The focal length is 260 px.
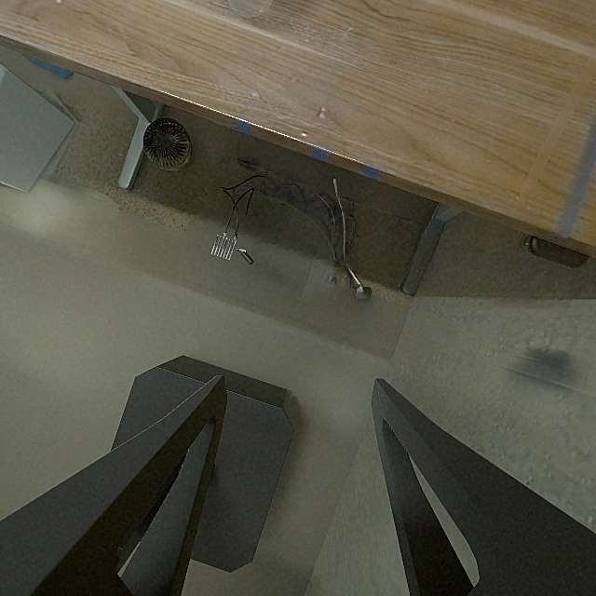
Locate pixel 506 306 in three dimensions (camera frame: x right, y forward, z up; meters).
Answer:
(0.516, 0.641, -0.022)

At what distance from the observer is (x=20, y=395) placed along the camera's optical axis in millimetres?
1189

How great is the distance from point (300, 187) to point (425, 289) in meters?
0.715

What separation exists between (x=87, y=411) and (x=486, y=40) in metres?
1.692

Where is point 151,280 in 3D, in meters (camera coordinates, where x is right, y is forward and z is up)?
(-0.676, 1.192, 0.079)

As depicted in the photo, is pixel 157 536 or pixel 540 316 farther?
pixel 540 316

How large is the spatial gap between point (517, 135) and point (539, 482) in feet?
1.768

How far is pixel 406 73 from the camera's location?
31.2 cm

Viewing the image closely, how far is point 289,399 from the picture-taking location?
1.086 m

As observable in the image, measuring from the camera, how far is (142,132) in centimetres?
117.2

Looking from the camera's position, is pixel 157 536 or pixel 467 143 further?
pixel 467 143

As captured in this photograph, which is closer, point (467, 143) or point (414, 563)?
point (414, 563)

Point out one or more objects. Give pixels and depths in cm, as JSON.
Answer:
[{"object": "dark ribbed cylinder", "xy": [171, 146], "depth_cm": 113.1}]

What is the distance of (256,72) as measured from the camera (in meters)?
0.315

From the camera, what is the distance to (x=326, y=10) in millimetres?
316

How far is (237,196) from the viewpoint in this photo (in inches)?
47.05

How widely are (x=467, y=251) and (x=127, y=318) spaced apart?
1426mm

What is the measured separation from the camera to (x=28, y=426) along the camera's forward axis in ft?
3.887
